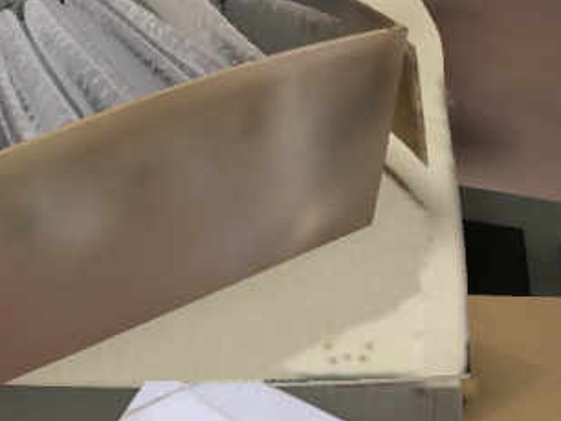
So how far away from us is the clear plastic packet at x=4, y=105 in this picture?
Somewhere near 21.7 centimeters.

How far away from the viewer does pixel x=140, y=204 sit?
About 21.6 centimeters from the camera.

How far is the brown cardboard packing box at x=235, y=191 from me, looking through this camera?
Depth: 23.9 centimeters.

